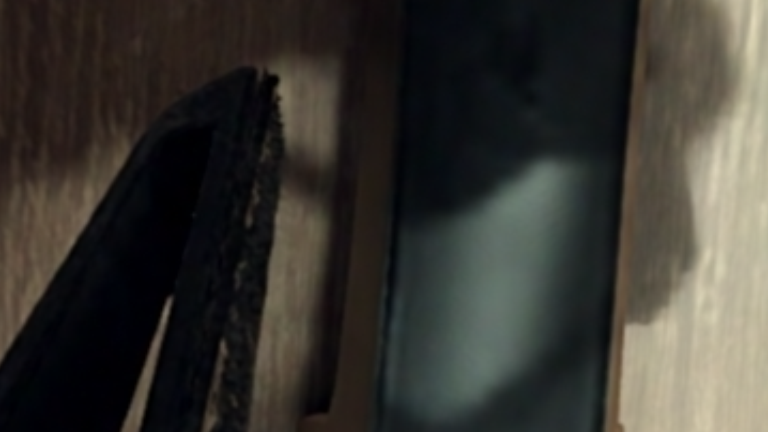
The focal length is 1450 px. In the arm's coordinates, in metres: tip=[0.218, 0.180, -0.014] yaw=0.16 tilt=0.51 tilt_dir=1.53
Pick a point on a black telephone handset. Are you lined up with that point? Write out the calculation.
Black telephone handset: pixel (508, 35)
Going straight down, the gripper lands at: (547, 39)
Error right in the picture ≈ -0.005 m
Error up in the picture ≈ 0.000 m
Picture right, in the arm's axes = (cos(yaw), sin(yaw)) = (cos(0.16), sin(0.16)) = (0.987, 0.159)
Picture up, in the arm's axes = (-sin(yaw), cos(yaw)) = (-0.159, 0.987)
Move = error right * picture right + error up * picture up = -0.005 * (0.987, 0.159) + 0.000 * (-0.159, 0.987) = (-0.005, -0.001) m
New position = tip + move = (0.218, 0.180) + (-0.005, -0.001) = (0.213, 0.179) m
Length of the move = sqrt((-0.005)^2 + (-0.001)^2) = 0.005 m
Lined up (within 0.02 m)? 0.005 < 0.02, so yes
